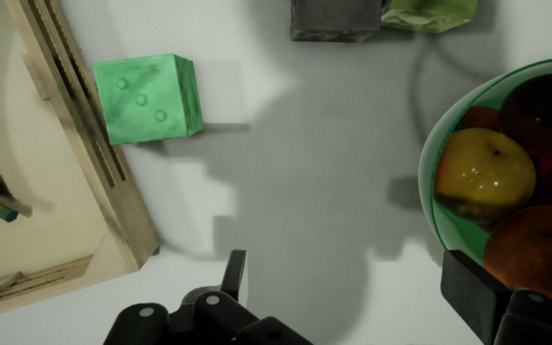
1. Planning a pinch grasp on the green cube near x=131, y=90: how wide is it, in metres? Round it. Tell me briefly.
roughly 0.07 m
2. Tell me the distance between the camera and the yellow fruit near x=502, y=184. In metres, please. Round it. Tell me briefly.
0.20 m, roughly.
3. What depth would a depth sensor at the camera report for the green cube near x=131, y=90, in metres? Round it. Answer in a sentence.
I'd say 0.23 m.
